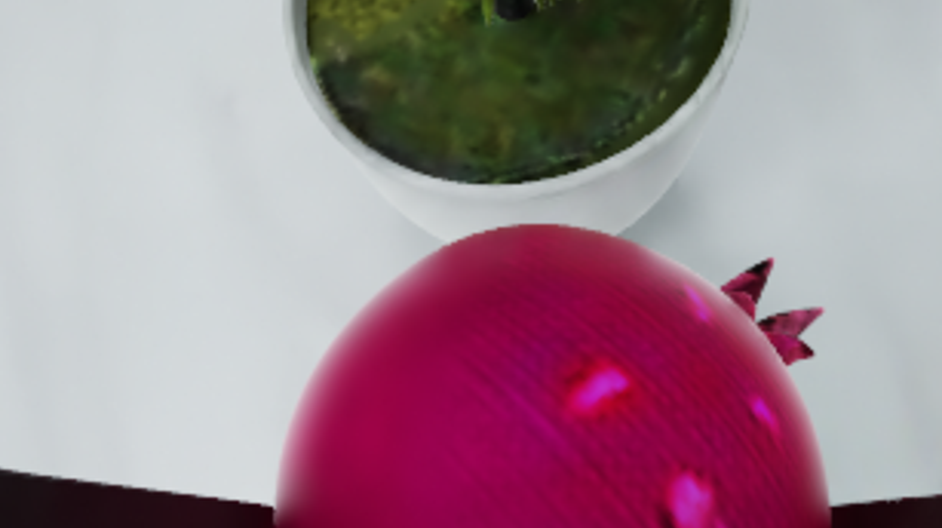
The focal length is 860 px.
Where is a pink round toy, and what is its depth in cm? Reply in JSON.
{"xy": [489, 489], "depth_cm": 8.6}
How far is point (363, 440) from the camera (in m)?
0.093
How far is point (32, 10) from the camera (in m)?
0.289
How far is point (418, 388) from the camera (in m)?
0.092
